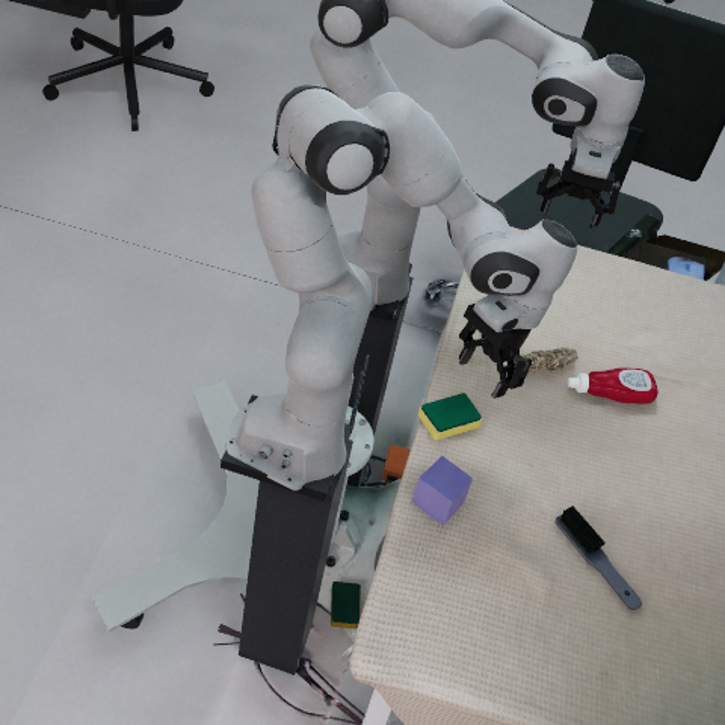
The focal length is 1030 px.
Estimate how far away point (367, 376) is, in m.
2.355
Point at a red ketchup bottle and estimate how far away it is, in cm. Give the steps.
Pixel: (639, 385)
Edge pixels: (589, 381), (656, 388)
Size in pixels = √((656 − 589)² + (388 − 381)²) = 67 px
Actual size ≈ 13.6 cm
Distance = focal length × actual size / size in pixels = 1030 × 13.6 / 67 = 209.1 cm
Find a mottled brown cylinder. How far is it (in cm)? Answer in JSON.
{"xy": [546, 361], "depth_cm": 209.7}
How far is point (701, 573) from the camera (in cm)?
182.5
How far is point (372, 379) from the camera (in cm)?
235.7
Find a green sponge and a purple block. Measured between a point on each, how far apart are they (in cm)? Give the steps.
Green sponge: pixel (340, 618), depth ≈ 235.8 cm
Purple block: pixel (444, 491), depth ≈ 179.9 cm
Gap across the image ≈ 39.2 cm
Depth gap = 235.8 − 179.9 = 55.9 cm
Total distance = √(gap across the image² + depth gap²) = √(39.2² + 55.9²) = 68.3 cm
